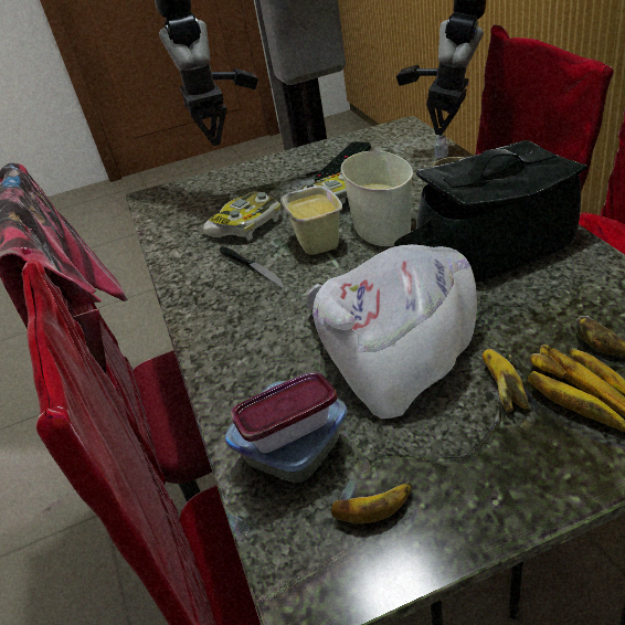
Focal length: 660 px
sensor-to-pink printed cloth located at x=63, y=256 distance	116 cm
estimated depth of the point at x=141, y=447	109 cm
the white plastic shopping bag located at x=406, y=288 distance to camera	86 cm
